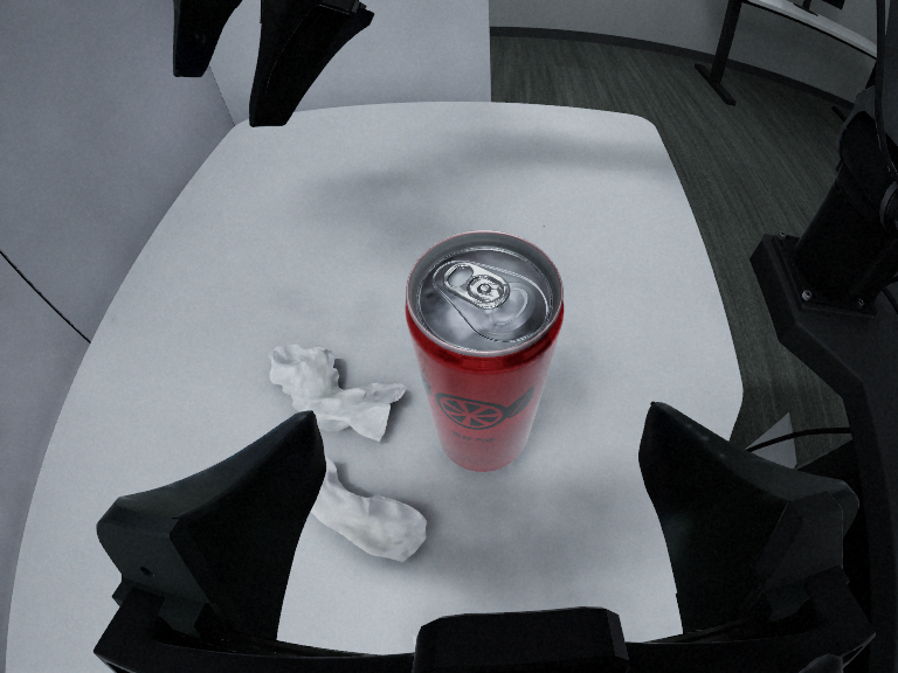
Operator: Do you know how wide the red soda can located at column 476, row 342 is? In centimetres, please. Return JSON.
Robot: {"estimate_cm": 4.9}
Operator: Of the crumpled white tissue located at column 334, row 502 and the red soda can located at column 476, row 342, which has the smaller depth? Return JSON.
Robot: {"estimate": "red soda can"}
